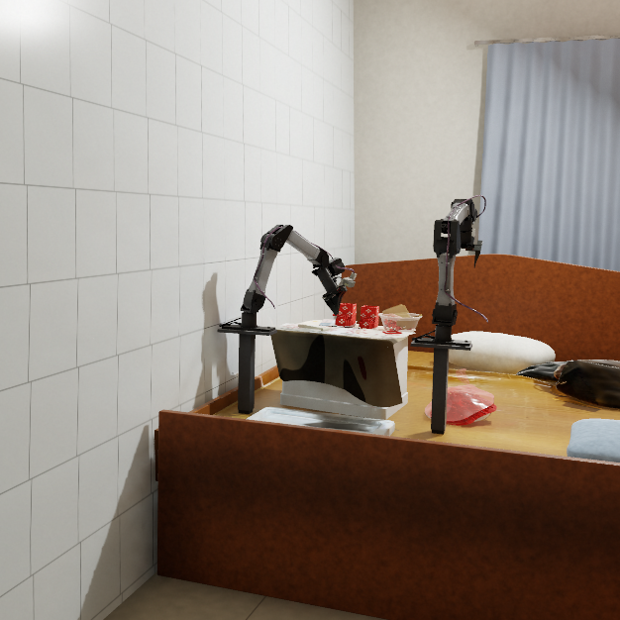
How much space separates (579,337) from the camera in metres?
4.564

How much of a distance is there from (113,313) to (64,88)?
2.306 ft

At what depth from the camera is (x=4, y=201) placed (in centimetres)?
196.5

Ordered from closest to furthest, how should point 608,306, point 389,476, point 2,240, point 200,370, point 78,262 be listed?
point 2,240, point 78,262, point 389,476, point 200,370, point 608,306

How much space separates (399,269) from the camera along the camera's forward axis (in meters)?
4.875

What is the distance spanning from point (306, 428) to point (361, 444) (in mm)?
188

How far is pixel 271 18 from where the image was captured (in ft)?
12.495

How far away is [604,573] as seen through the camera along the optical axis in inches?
89.48

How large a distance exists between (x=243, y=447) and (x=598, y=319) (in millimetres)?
2726

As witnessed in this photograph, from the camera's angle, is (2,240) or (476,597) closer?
(2,240)

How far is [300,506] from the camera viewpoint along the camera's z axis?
2.568 meters

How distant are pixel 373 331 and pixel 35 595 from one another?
1723 millimetres

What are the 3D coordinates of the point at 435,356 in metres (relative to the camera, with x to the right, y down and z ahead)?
(0.478, 0.176, 2.969)

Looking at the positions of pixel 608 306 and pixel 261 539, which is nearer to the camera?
pixel 261 539

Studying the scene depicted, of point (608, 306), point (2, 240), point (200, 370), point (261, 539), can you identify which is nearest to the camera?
point (2, 240)

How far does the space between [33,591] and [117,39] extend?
1.657 meters

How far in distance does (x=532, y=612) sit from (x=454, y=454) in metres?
0.520

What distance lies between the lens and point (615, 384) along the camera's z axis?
3565mm

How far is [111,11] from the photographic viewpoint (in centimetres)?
241.2

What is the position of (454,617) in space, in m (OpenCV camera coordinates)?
(0.447, 0.952, 2.436)

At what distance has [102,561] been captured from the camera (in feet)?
8.070

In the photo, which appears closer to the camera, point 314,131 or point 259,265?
point 259,265

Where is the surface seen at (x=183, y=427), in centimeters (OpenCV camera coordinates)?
(-43.2, 40.1, 268.1)
